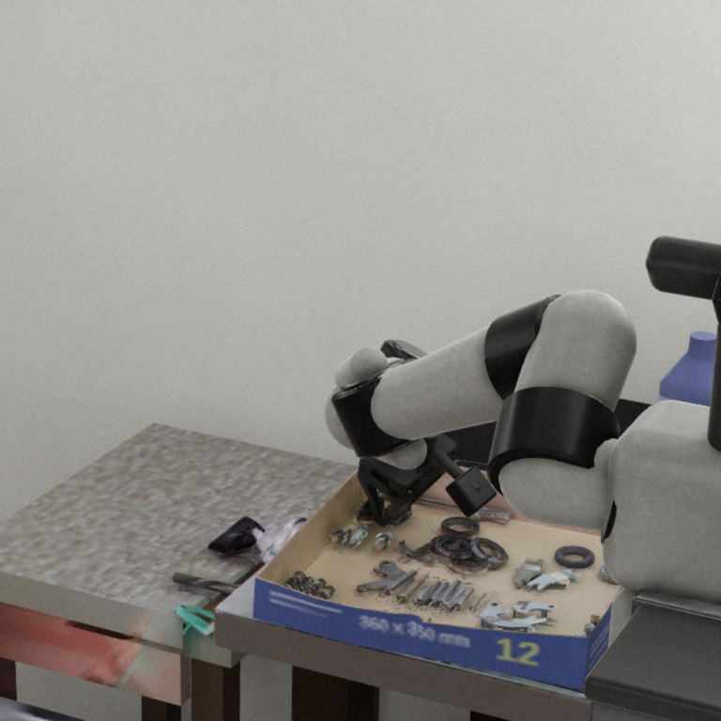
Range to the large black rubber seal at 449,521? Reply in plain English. From the lens, the large black rubber seal at 449,521 is about 2.29 meters away.
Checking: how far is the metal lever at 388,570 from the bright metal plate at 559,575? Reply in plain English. Measured point to point, the metal lever at 388,570 and the bright metal plate at 559,575 are 0.18 meters apart.
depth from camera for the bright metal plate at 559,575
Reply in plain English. The bright metal plate at 559,575 sits 2.17 meters from the camera.
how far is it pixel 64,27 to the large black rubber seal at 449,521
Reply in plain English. A string stretched from pixel 64,27 to the large black rubber seal at 449,521 would measure 1.06 meters.
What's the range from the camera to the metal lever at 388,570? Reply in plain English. The metal lever at 388,570 appears at a camera distance of 2.18 meters.
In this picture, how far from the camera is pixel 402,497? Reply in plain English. The camera sees pixel 402,497 at a depth of 2.23 meters.
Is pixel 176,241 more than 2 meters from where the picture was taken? yes
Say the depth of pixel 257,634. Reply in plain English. From the lens, pixel 257,634 is about 2.09 meters away.
